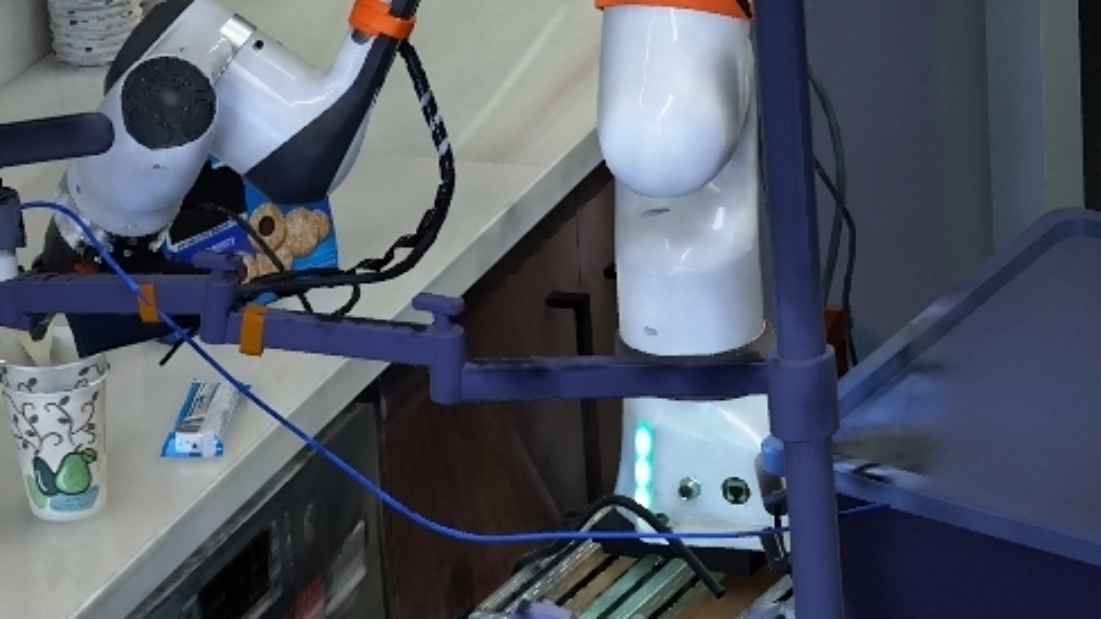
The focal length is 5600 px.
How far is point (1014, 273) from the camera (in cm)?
439.5
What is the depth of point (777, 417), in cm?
390.6
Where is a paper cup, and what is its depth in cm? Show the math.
Pixel: (73, 473)
Opposite edges: (16, 449), (105, 438)
Size in the image = sqrt((105 - 16)^2 + (449 - 438)^2) = 90 px
Physical size: about 6.9 cm
Distance from the camera = focal length * physical size / size in the image = 5600 * 6.9 / 90 = 429.3 cm
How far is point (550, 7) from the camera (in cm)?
538.2
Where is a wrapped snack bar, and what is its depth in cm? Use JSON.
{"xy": [212, 417], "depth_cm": 445.9}
